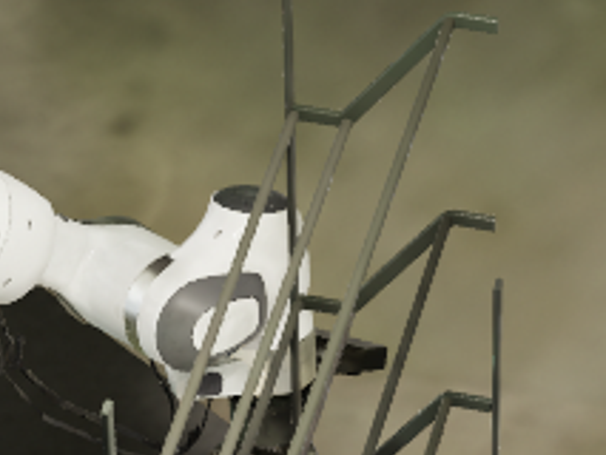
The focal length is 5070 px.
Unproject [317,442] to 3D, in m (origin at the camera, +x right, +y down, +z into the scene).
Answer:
(0.017, 0.250, 5.905)

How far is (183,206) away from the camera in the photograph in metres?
6.219

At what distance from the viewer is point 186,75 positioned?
640.4cm

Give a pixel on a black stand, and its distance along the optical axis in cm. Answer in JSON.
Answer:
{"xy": [431, 38], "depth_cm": 393.8}

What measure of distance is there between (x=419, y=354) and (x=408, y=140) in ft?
7.263

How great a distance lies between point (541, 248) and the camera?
20.166 ft

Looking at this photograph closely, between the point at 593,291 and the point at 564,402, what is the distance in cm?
19.6

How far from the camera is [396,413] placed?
5.938 m

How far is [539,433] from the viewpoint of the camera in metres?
5.908

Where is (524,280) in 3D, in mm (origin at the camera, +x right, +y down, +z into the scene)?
(267, 63, 6105)

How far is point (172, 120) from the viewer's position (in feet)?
20.798

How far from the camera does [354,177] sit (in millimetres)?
6251

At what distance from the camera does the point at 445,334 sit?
237.70 inches
